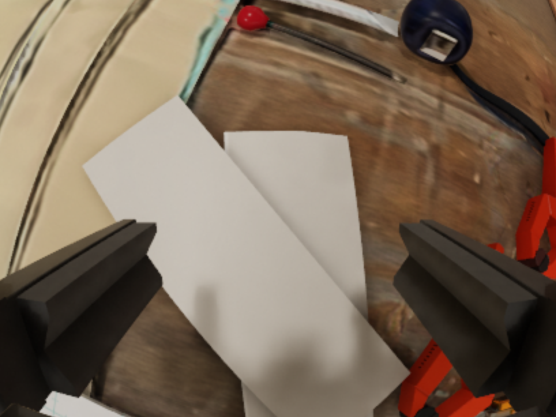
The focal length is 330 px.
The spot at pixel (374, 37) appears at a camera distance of 257mm.
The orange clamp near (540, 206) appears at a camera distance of 215mm.
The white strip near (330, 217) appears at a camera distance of 208mm.
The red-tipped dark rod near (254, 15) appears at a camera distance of 225mm.
